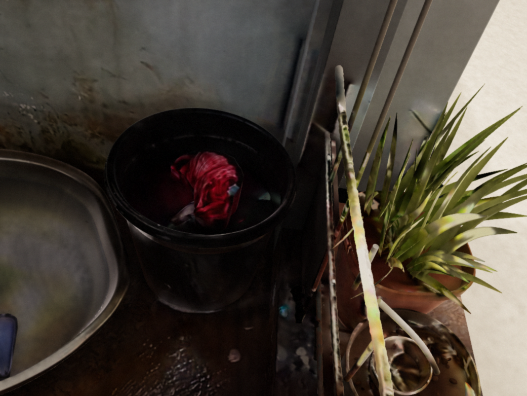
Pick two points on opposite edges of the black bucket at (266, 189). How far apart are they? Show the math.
Real size ≈ 40.0 cm
Edge pixels: (170, 109), (248, 287)
Size in the image = √((248 - 170)² + (287 - 109)²) = 194 px
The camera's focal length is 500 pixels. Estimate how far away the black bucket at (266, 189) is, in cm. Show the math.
Distance = focal length · real size / size in the image = 500 · 40.0 / 194 = 103.1 cm
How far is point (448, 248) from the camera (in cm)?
72.3
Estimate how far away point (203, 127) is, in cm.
105.7
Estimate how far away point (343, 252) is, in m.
0.822
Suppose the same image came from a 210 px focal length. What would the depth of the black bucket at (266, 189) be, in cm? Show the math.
Distance = focal length · real size / size in the image = 210 · 40.0 / 194 = 43.3 cm
